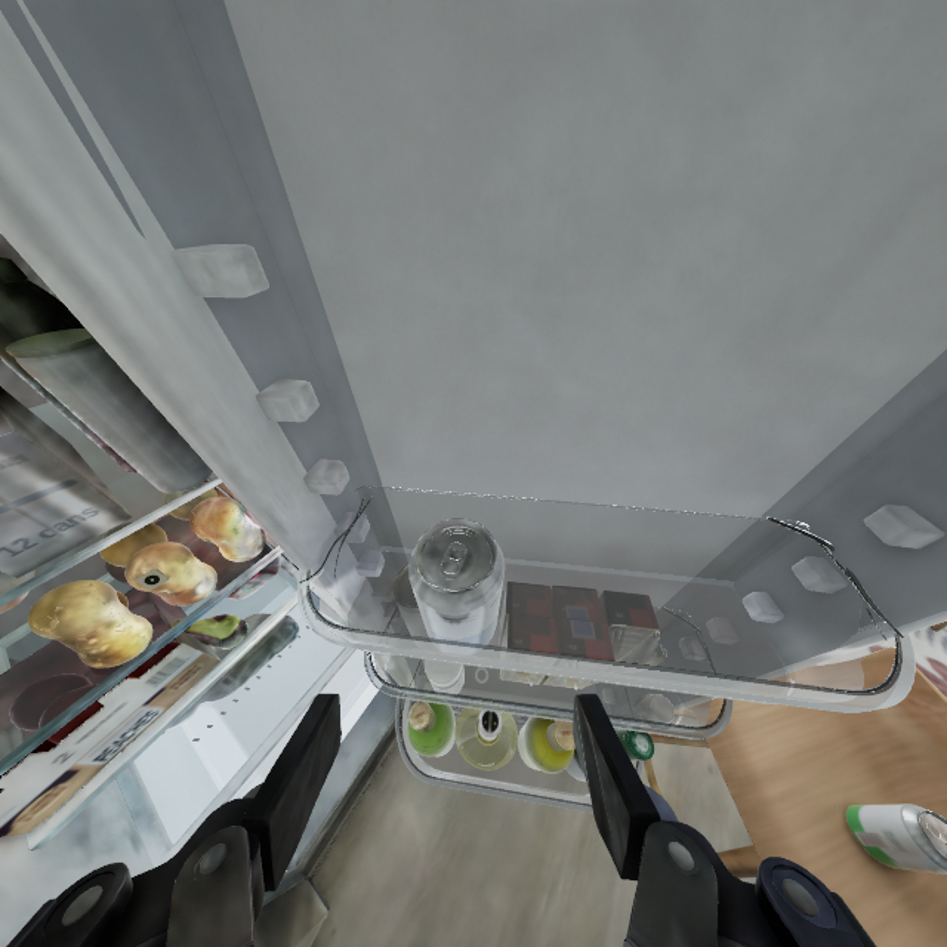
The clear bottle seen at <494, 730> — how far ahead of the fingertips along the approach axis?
Still 197 mm.
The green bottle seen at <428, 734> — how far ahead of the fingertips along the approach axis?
Still 245 mm.
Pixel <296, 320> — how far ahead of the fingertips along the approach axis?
Still 70 mm.
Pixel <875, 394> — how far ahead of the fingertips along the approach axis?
Still 67 mm.
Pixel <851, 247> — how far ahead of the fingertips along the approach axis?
Still 30 mm.
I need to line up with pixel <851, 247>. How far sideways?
Estimate: 176 mm right.
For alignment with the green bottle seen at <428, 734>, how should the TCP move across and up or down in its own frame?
Shift 56 mm left and 298 mm down.
